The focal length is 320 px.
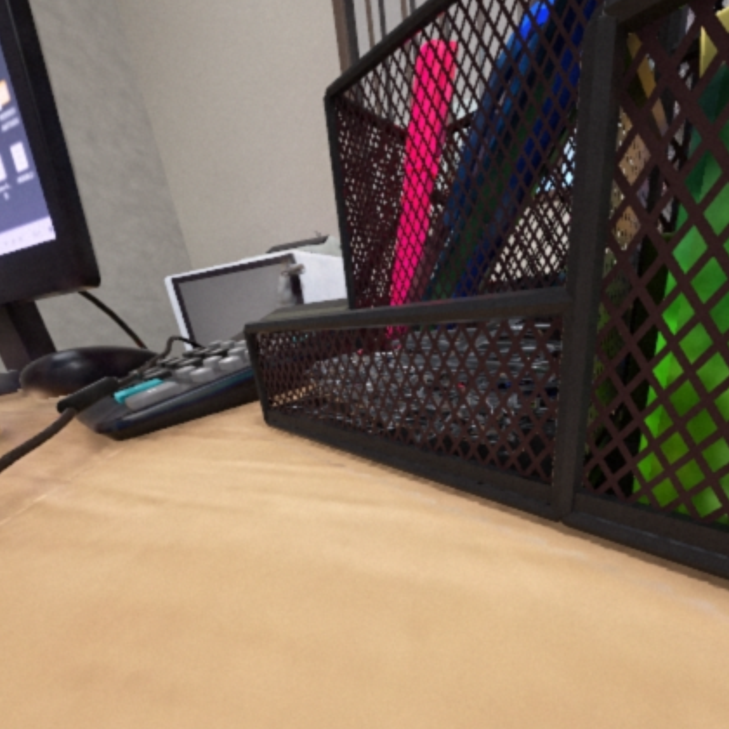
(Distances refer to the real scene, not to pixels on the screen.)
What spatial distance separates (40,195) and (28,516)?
21.4 cm

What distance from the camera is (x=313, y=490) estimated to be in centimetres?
7.2

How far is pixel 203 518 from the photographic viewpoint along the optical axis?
0.07 meters

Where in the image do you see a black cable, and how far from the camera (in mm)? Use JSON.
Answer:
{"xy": [78, 401], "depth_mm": 116}

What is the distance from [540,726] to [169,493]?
87mm

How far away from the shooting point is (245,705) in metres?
0.03

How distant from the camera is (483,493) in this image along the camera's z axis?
0.06 m

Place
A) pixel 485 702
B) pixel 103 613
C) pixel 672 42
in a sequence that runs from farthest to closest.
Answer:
pixel 672 42 > pixel 103 613 > pixel 485 702

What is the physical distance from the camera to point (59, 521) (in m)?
0.07

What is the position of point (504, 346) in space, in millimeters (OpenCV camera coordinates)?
(41, -2, 90)

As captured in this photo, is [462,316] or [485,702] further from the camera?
[462,316]

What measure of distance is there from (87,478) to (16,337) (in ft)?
1.13

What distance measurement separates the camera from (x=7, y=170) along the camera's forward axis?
0.23 meters

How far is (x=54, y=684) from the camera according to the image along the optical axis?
35mm

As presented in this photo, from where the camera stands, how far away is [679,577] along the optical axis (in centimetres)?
3.5

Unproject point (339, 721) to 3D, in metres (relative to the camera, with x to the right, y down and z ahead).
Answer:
(-0.002, 0.037, 0.026)
